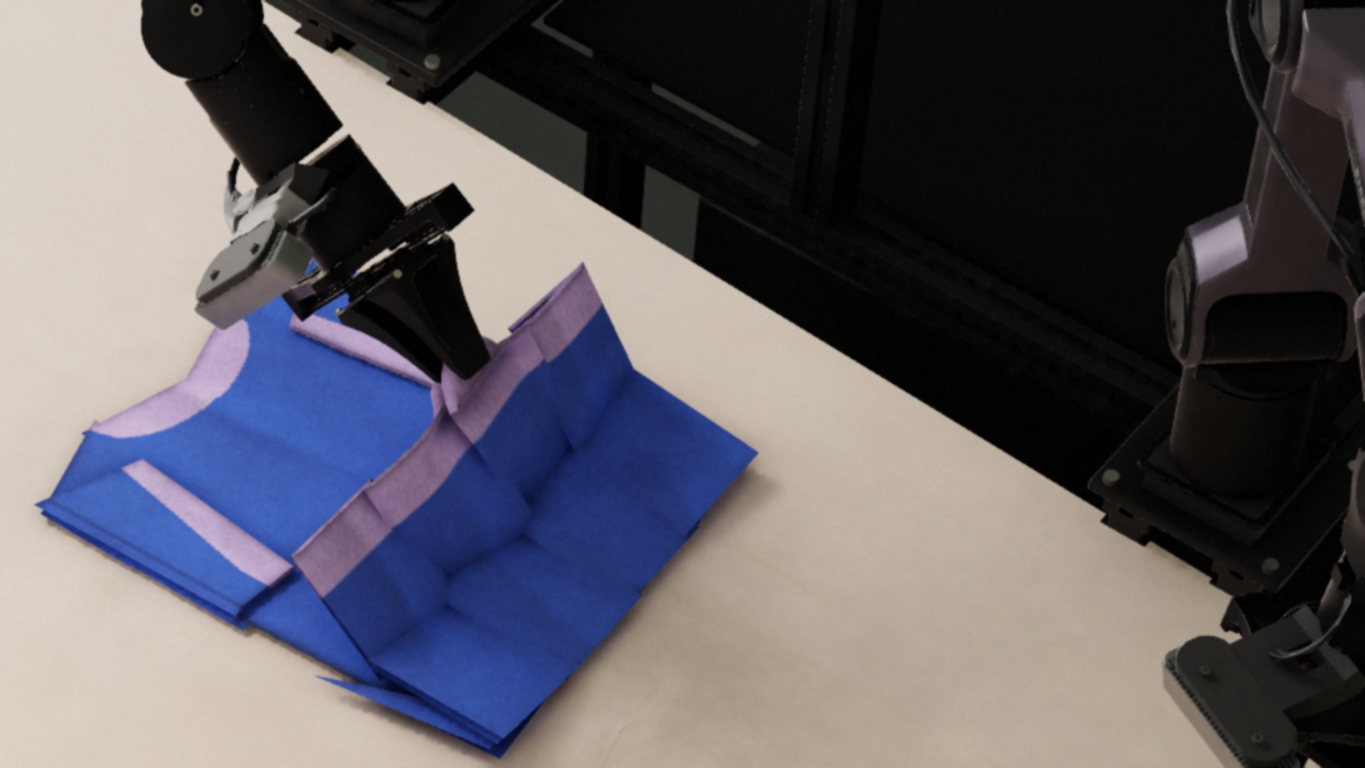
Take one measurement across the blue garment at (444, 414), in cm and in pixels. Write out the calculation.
Actual size ≈ 25.1 cm
Endpoints: (263, 631), (548, 292)
Size in pixels = √((548 - 263)² + (631 - 292)²) = 443 px
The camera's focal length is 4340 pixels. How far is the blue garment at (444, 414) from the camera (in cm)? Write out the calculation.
Distance = focal length · actual size / size in pixels = 4340 · 25.1 / 443 = 245.9 cm
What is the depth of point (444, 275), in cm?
234.3
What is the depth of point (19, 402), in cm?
245.5
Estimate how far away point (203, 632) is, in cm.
234.8
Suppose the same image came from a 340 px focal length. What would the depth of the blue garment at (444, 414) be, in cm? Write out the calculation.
Distance = focal length · actual size / size in pixels = 340 · 25.1 / 443 = 19.3 cm
